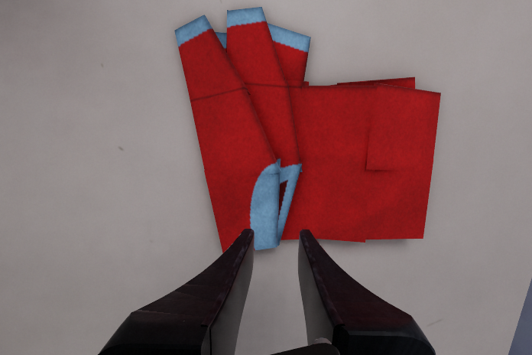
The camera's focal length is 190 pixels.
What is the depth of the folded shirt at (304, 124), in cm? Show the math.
Real span ≈ 24.5 cm
Edge pixels: (197, 133), (438, 115)
Span in pixels = √((438 - 197)² + (133 - 115)²) = 242 px
Depth = focal length · real span / span in pixels = 190 · 24.5 / 242 = 19.2 cm
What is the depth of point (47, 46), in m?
0.170
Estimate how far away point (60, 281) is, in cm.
19.1
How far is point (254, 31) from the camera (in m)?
0.178
